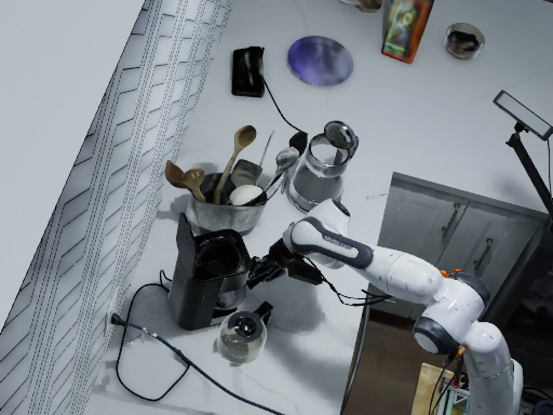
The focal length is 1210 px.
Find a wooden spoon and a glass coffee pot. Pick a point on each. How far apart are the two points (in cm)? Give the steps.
Wooden spoon: pixel (250, 137), depth ≈ 334.9 cm
Glass coffee pot: pixel (242, 334), depth ≈ 315.5 cm
Gap in the image plane ≈ 52.5 cm
Depth gap = 334.9 - 315.5 = 19.4 cm
Straight-line distance = √(gap in the image plane² + depth gap²) = √(52.5² + 19.4²) = 56.0 cm
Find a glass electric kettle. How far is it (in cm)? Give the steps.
Location: (325, 148)
Opposite edges: (302, 157), (346, 174)
Apparent span = √((346 - 302)² + (174 - 157)²) = 47 px
Physical span ≈ 13.6 cm
Distance = focal length · physical span / apparent span = 1210 · 13.6 / 47 = 350.1 cm
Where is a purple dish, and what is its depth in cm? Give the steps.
Location: (325, 59)
Opposite edges: (287, 54), (352, 67)
Apparent span = √((352 - 287)² + (67 - 54)²) = 66 px
Physical span ≈ 21.7 cm
Distance = focal length · physical span / apparent span = 1210 · 21.7 / 66 = 397.8 cm
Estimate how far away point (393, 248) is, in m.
4.045
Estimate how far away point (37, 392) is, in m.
2.145
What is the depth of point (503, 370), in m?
2.884
